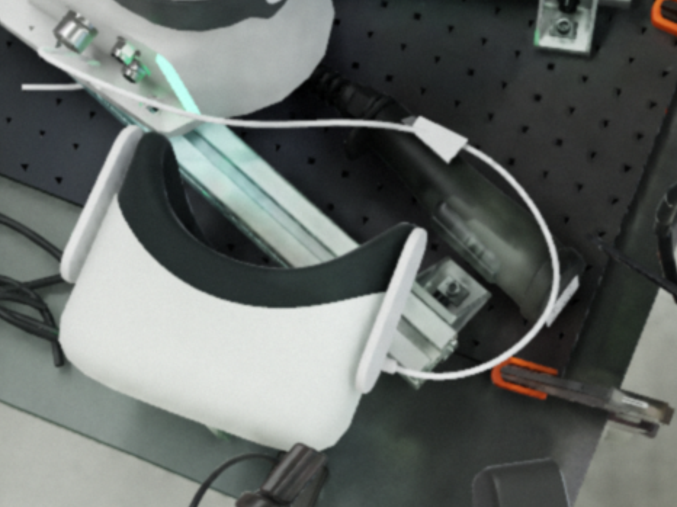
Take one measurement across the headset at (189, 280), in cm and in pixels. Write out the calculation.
True size ≈ 20.0 cm
Opposite edges: (70, 237), (387, 352)
Apparent size = √((387 − 70)² + (352 − 237)²) = 337 px
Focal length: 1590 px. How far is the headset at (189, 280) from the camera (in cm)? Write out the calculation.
Distance = focal length × true size / apparent size = 1590 × 20.0 / 337 = 94.4 cm
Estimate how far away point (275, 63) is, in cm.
102.4
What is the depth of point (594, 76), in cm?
111.4
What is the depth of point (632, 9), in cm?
113.1
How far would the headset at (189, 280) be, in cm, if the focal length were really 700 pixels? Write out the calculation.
Distance = focal length × true size / apparent size = 700 × 20.0 / 337 = 41.5 cm
